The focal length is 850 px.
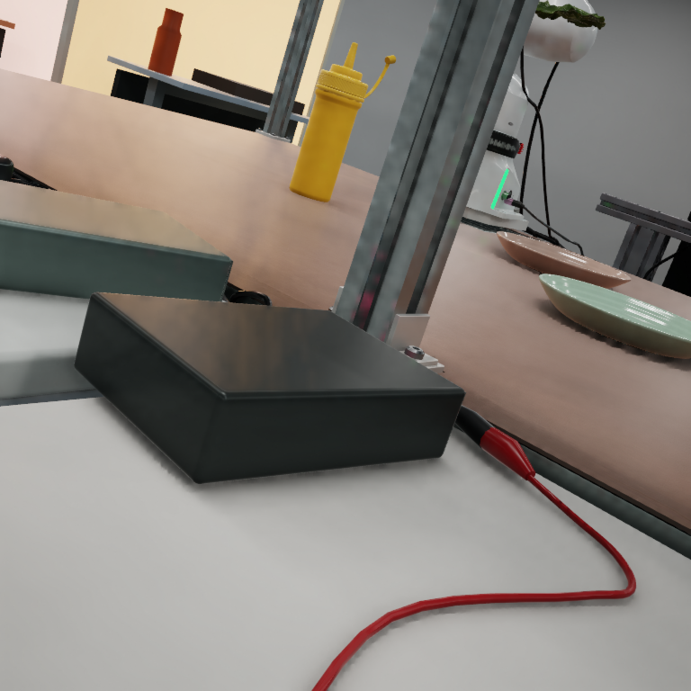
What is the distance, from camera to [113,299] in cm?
34.9

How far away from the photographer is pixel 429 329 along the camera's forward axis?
0.611 meters

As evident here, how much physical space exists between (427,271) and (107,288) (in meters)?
0.182

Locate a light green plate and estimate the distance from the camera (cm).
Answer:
[607,316], 78.2 cm

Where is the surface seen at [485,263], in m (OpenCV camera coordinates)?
(0.177, -0.104, 1.069)

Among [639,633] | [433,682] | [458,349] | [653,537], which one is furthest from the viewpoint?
[458,349]

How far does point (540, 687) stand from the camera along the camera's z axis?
24.8cm

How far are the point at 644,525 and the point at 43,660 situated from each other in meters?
0.296

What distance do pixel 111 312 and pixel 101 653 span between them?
0.164 metres

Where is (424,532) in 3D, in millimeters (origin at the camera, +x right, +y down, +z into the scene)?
(30, 71, 320)

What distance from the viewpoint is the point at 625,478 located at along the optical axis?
0.430 meters

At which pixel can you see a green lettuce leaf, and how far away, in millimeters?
(568, 11), 1097 millimeters

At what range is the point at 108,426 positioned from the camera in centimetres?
32.1

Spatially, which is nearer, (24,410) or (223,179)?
(24,410)

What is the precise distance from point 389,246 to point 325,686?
32.0 cm

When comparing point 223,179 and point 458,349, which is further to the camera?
point 223,179

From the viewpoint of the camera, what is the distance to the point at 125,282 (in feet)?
1.518

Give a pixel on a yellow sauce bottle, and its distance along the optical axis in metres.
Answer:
(336, 121), 1.103 metres

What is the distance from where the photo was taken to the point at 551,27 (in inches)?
55.87

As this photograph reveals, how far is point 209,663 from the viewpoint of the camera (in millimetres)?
213
